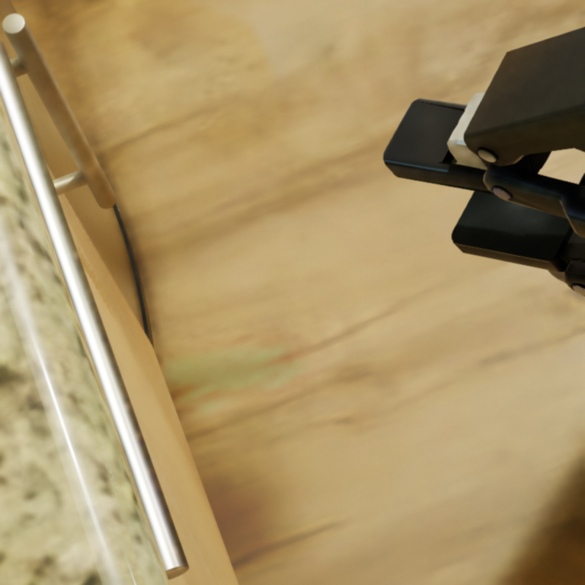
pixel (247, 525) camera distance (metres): 1.37
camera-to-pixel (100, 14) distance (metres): 1.53
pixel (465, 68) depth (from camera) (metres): 1.48
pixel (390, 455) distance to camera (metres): 1.38
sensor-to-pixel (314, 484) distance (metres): 1.38
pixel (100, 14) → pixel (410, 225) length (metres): 0.32
